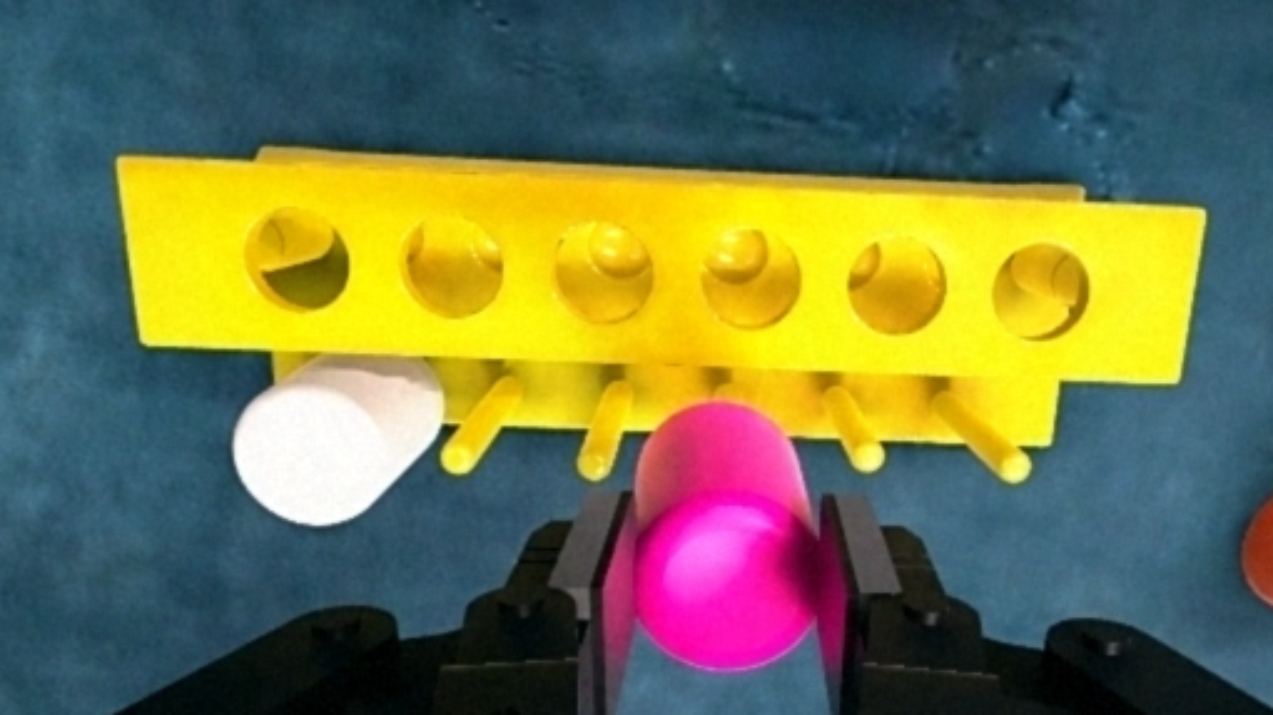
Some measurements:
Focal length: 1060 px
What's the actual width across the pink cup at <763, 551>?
3 cm
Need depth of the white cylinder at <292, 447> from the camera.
24 cm
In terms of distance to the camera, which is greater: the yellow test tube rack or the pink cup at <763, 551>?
the yellow test tube rack
